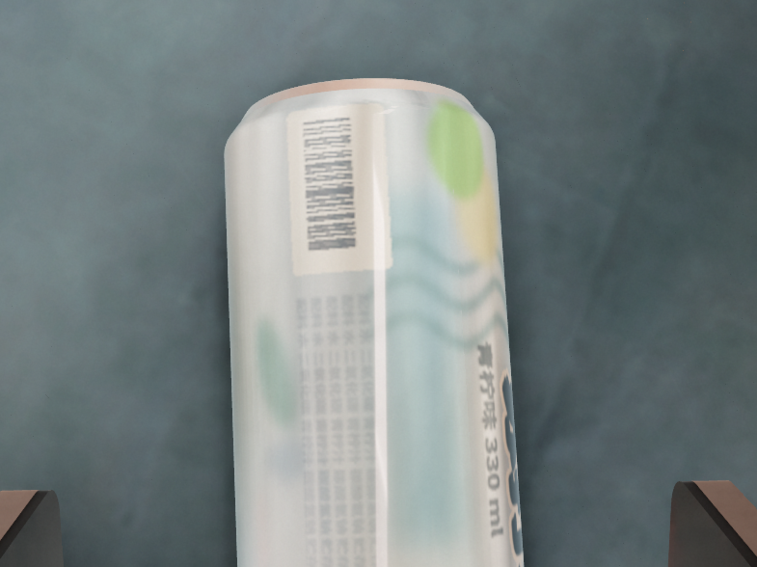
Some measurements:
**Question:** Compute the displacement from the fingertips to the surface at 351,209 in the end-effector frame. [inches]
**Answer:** Left: 0.1 inches, up: 1.6 inches, forward: 1.9 inches

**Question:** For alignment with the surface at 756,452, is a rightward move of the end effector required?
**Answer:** Yes

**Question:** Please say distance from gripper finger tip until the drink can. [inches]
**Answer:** Approximately 1.8 inches

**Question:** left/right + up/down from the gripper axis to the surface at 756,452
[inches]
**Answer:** Right: 3.7 inches, down: 0.9 inches

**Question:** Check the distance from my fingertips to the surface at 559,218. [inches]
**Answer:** Approximately 4.7 inches

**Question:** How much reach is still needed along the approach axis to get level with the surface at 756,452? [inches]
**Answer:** Approximately 3.6 inches

